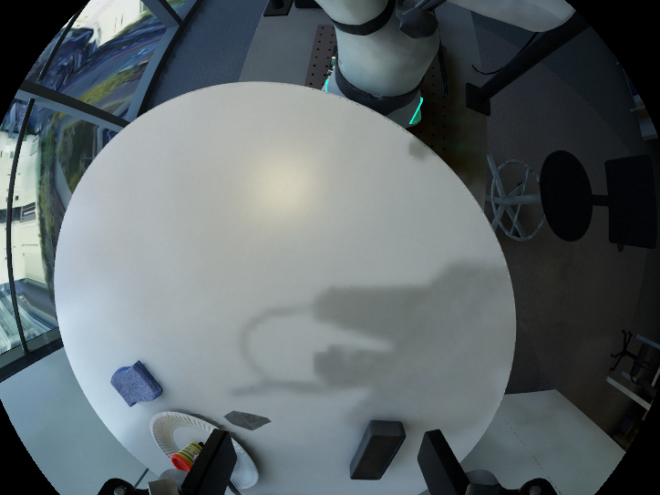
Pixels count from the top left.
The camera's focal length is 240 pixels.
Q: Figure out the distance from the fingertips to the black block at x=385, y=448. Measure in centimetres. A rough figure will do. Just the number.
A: 26
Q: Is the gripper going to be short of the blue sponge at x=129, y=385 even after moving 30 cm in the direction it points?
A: No.
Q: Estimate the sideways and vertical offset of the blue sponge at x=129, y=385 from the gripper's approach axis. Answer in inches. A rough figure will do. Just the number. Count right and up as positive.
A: -13, -6
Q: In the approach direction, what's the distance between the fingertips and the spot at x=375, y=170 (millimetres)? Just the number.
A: 162
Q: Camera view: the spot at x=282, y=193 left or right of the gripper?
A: left
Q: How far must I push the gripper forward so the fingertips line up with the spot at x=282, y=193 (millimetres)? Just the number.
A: 166
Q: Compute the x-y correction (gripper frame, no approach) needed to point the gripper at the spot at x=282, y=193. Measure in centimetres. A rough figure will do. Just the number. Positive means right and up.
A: -5, 14
